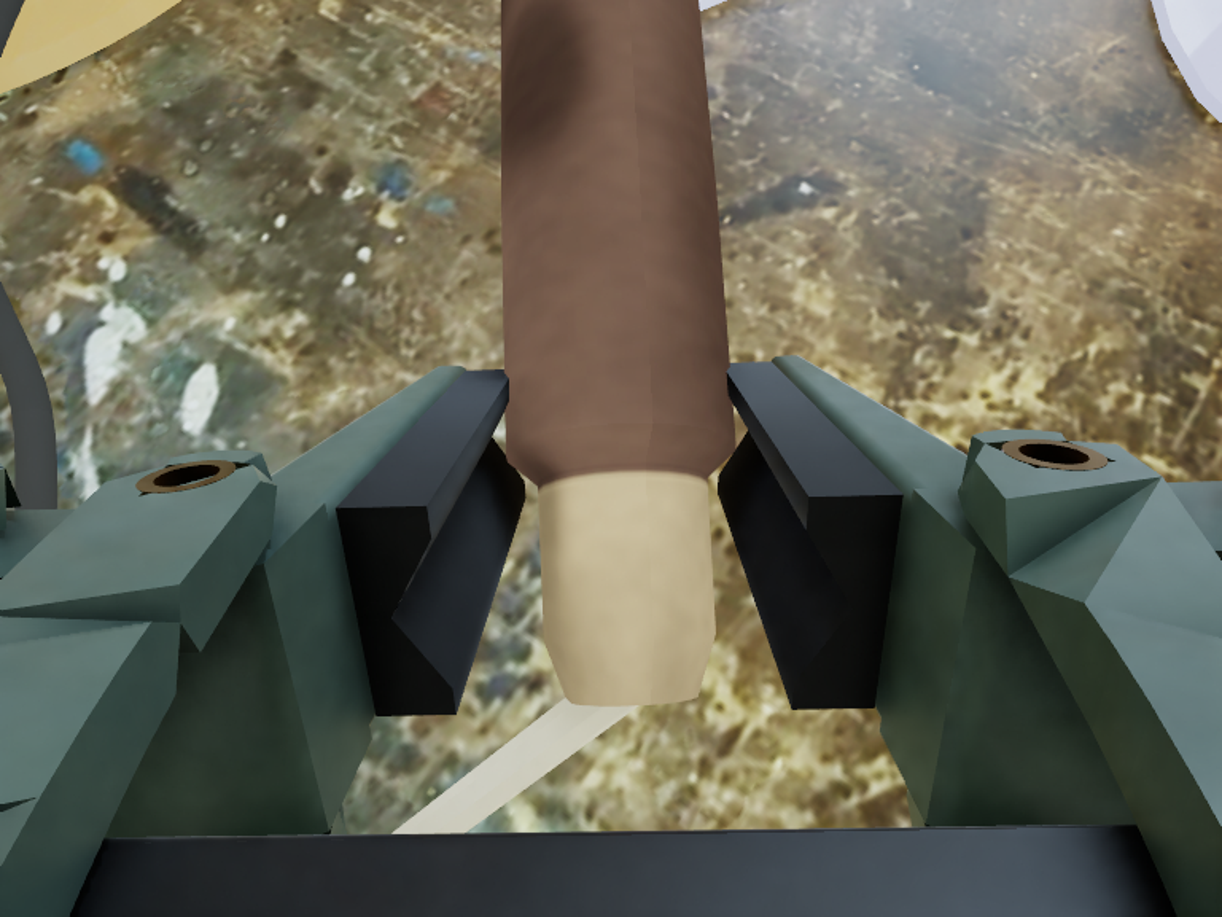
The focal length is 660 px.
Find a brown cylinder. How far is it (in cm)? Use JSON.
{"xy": [637, 279], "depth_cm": 8.7}
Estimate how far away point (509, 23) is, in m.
0.11
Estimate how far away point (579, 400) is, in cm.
8.4
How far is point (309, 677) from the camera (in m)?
0.05
